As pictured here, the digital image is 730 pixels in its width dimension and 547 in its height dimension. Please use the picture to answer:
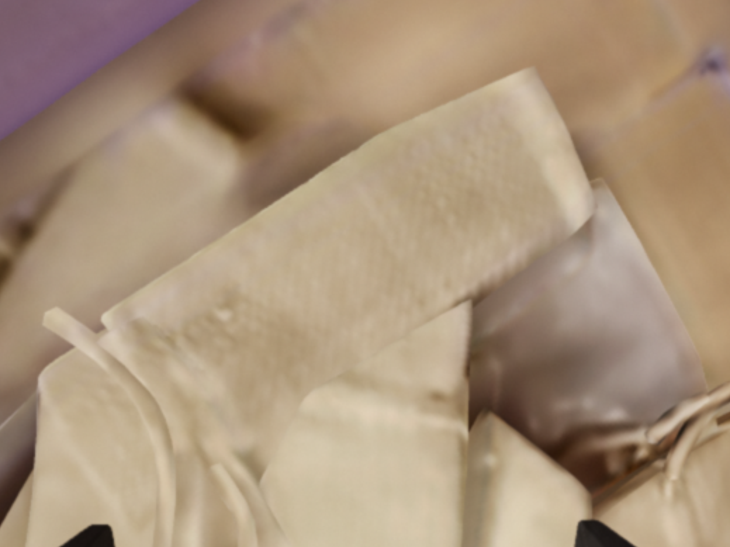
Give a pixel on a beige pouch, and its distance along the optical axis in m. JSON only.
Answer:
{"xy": [388, 512], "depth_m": 0.113}

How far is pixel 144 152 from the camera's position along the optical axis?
0.14 meters

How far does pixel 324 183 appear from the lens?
11.1cm

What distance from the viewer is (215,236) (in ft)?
0.46

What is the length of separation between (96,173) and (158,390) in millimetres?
51

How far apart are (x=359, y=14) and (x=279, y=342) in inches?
2.59

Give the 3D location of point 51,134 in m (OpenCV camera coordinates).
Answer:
(-0.061, -0.027, 0.136)

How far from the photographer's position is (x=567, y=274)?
131 millimetres

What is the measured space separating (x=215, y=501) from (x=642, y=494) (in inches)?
3.03

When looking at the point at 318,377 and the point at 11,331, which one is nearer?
the point at 318,377

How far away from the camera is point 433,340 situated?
0.11 meters

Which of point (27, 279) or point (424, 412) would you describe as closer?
point (424, 412)

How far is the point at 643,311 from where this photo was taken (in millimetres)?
132

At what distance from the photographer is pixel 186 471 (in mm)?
111

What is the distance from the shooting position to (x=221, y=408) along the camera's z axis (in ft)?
0.37

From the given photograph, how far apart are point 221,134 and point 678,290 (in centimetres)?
9.8

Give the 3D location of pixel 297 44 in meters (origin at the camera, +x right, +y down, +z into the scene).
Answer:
(-0.013, -0.044, 0.135)
